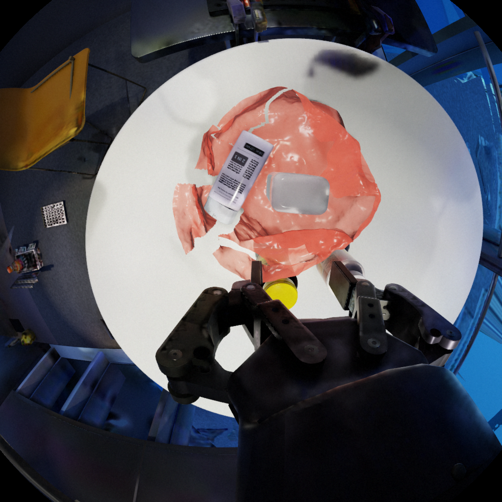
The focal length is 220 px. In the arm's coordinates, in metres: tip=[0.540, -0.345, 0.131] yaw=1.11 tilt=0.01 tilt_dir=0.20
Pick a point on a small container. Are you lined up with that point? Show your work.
Small container: at (293, 186)
Going straight down, the gripper lands at: (284, 244)
Error right in the image ~ 0.005 m
Error up in the image ~ 0.059 m
Image right, in the arm's axes = (cos(yaw), sin(yaw)) = (cos(1.11), sin(1.11)) = (0.445, 0.896)
Image up, in the arm's axes = (-sin(yaw), cos(yaw)) = (-0.896, 0.445)
Move = error right * image right + error up * image up = 0.005 * (0.445, 0.896) + 0.059 * (-0.896, 0.445) = (-0.051, 0.031) m
New position = tip + move = (0.540, -0.345) + (-0.051, 0.031) = (0.489, -0.314) m
Length of the move = sqrt((-0.051)**2 + 0.031**2) = 0.060 m
Lined up (within 0.02 m)? 0.060 >= 0.02, so no
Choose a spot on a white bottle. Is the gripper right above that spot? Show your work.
White bottle: at (255, 148)
Going straight down, the gripper lands at: (284, 244)
Error right in the image ~ -0.031 m
Error up in the image ~ 0.102 m
Image right, in the arm's axes = (cos(yaw), sin(yaw)) = (cos(1.11), sin(1.11)) = (0.445, 0.896)
Image up, in the arm's axes = (-sin(yaw), cos(yaw)) = (-0.896, 0.445)
Move = error right * image right + error up * image up = -0.031 * (0.445, 0.896) + 0.102 * (-0.896, 0.445) = (-0.105, 0.018) m
New position = tip + move = (0.540, -0.345) + (-0.105, 0.018) = (0.435, -0.327) m
Length of the move = sqrt((-0.105)**2 + 0.018**2) = 0.107 m
Lined up (within 0.02 m)? 0.107 >= 0.02, so no
